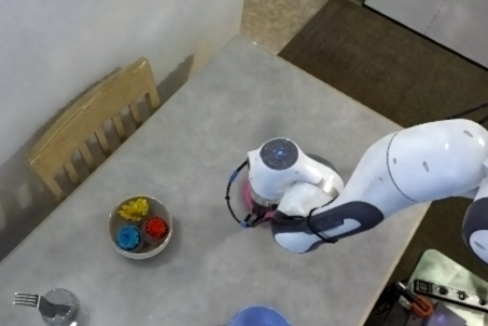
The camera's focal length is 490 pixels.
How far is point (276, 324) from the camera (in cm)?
107.4
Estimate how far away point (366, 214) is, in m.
0.735
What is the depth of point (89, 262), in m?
1.155
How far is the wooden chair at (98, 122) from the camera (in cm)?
130.5
